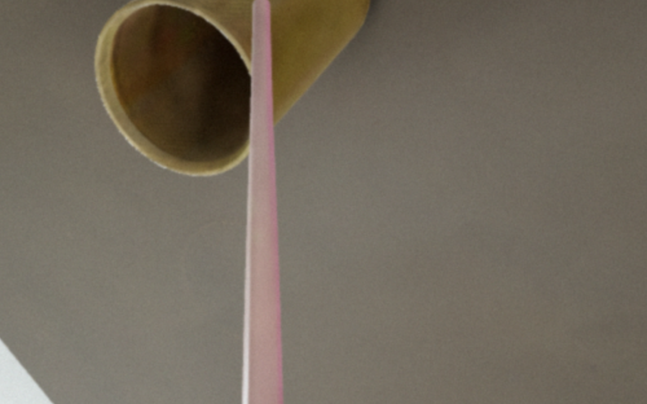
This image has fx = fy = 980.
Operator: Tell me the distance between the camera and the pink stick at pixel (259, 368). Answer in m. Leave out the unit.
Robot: 0.181
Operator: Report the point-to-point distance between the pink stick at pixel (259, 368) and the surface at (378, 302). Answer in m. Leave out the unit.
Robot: 0.428
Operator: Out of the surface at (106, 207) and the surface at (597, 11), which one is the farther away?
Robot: surface at (106, 207)
